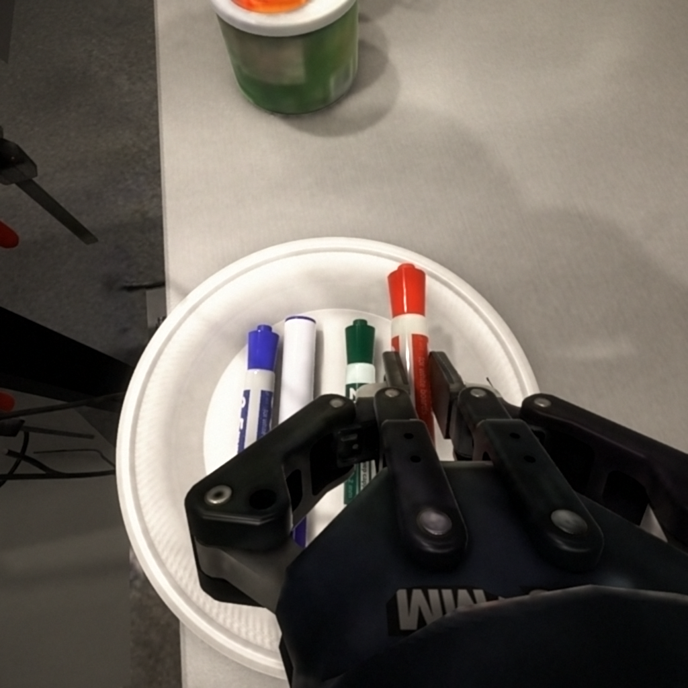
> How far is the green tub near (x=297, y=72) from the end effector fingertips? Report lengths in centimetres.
Approximately 22.9 cm.
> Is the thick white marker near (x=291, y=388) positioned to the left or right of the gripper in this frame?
Left.
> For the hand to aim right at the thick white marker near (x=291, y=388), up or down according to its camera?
Down.
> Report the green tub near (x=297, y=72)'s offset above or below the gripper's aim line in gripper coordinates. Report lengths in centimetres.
15.1 cm up.
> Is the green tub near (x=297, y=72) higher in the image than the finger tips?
Yes.
